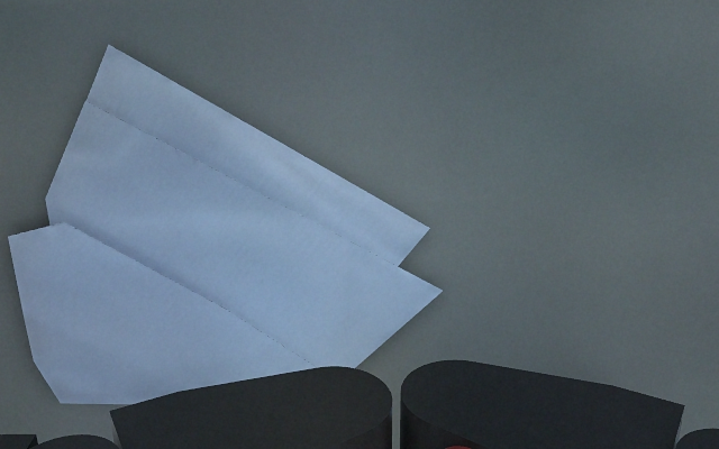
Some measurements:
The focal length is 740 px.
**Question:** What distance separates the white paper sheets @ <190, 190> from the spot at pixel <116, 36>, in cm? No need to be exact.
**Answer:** ~7 centimeters

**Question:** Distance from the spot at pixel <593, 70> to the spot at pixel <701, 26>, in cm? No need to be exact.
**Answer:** ~4 centimeters

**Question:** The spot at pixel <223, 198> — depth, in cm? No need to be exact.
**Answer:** ~31 centimeters

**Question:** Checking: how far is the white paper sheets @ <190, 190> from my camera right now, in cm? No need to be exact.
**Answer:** ~31 centimeters

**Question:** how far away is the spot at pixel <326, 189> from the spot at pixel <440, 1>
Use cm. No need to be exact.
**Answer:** ~9 centimeters

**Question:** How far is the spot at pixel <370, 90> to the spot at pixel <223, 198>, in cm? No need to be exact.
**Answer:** ~8 centimeters

